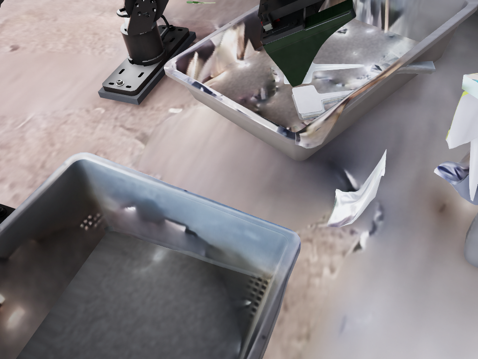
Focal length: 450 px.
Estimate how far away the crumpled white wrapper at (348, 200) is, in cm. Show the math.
Actual size: about 10.4 cm
Edge pixels: (326, 226), (385, 159)
Size in the image = sqrt((385 - 326)^2 + (226 - 159)^2) = 89 px
Depth = focal length * actual size / size in the image = 450 * 10.4 / 89 = 52.6 cm
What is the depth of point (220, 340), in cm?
46.0
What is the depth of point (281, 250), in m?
0.47
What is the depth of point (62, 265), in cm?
52.0
